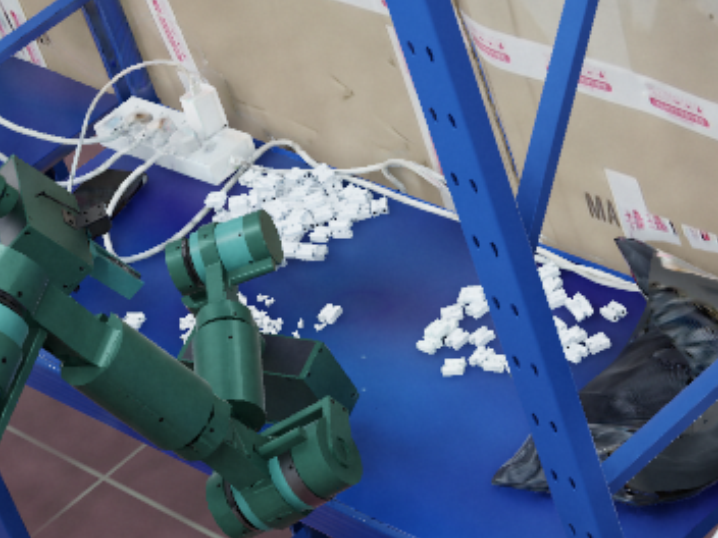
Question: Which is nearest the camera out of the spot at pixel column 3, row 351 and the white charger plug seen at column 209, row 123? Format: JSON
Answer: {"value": "spot at pixel column 3, row 351"}

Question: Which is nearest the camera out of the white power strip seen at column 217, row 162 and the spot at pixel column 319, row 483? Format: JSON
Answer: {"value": "spot at pixel column 319, row 483"}

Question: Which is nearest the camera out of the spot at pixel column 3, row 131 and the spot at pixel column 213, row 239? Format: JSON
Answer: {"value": "spot at pixel column 213, row 239"}

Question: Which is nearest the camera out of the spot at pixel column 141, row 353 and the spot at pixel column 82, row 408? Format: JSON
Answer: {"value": "spot at pixel column 141, row 353"}

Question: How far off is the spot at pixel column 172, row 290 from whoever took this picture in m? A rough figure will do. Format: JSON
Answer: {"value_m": 3.2}

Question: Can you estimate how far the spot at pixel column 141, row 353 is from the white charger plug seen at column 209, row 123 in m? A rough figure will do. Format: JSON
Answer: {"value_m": 1.1}

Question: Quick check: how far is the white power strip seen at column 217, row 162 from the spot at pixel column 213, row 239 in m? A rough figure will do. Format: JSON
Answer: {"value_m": 0.7}

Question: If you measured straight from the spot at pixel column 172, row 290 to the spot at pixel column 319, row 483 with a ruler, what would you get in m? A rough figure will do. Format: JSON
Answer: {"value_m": 0.8}

